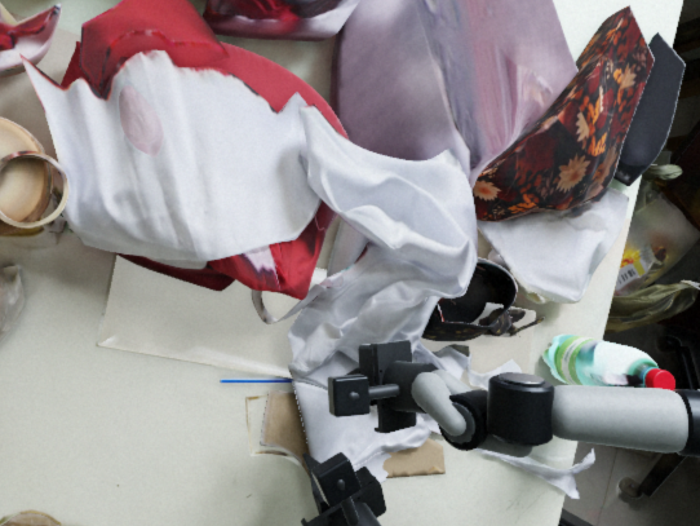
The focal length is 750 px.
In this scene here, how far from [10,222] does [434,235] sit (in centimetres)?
48.6

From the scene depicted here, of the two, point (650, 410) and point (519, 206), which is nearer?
point (650, 410)

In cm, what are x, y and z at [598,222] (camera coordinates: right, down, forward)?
(34.8, -6.1, 113.4)

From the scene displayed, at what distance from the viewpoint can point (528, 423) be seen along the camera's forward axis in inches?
31.21

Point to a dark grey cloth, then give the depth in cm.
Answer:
(654, 111), 118.4 cm

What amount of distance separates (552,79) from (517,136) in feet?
0.37

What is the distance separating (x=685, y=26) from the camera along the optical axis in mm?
2119

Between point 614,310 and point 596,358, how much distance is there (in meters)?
0.41

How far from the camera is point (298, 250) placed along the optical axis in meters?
0.91

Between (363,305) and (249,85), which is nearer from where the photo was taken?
(249,85)

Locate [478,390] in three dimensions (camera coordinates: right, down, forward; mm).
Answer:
(136, 137, 870)

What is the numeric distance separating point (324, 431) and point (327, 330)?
142mm

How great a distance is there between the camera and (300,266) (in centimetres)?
91.4

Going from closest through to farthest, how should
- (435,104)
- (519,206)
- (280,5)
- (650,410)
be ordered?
1. (650,410)
2. (280,5)
3. (435,104)
4. (519,206)

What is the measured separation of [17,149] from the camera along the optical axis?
2.498ft

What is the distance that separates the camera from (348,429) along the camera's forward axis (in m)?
1.04

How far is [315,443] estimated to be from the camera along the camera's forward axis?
40.29 inches

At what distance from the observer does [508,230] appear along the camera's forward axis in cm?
109.5
